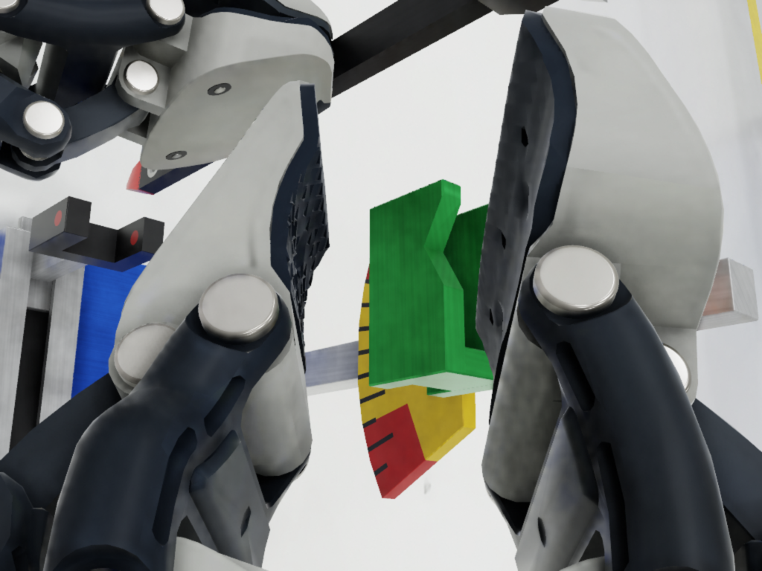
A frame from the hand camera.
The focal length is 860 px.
(1) Am I, at my fingertips, closer than 0.1 meters to the black u-shaped bracket? (yes/no)
Solution: No.
(2) Am I, at my fingertips, closer than 0.4 meters to the surface at (63, 316)? (yes/no)
Solution: Yes.
(3) Am I, at my fingertips, closer than 0.2 meters to the surface at (165, 155)? (yes/no)
Solution: Yes.
